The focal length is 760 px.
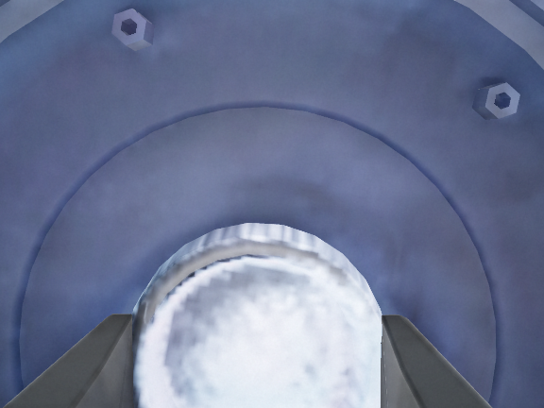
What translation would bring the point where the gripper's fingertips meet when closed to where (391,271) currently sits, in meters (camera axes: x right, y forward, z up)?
(0.018, 0.001, 0.010)

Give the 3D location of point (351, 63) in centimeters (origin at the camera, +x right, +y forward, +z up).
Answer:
(1.0, 9.3, 1.7)

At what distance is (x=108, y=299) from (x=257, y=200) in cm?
2.4

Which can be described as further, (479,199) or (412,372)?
(479,199)

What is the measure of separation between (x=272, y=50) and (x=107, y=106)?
0.022 metres

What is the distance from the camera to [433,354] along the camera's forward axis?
8.1cm

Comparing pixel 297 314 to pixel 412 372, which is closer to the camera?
pixel 412 372

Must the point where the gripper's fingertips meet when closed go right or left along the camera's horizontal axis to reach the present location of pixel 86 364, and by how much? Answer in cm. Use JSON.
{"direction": "left", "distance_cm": 1.7}

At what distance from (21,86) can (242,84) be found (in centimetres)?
2.7

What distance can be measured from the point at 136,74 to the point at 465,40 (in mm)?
39

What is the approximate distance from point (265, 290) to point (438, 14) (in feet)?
0.131

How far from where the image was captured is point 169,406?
98 millimetres

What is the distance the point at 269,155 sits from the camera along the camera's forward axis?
0.099 meters

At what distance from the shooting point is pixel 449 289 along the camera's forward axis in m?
0.101

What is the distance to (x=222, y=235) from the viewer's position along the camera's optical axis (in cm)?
9.5

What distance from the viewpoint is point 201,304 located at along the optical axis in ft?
0.322

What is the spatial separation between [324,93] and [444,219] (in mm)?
23

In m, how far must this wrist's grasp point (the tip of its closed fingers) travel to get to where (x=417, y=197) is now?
0.029

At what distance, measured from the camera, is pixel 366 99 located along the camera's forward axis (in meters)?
0.095

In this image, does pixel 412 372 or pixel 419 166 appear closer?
pixel 412 372

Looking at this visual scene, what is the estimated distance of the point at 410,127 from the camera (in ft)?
0.314

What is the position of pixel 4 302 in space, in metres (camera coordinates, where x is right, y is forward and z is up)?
(-0.035, 0.100, -0.013)

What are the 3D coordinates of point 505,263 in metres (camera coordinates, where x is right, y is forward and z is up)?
(0.030, 0.098, -0.008)

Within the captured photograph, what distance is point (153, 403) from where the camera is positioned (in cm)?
9.6
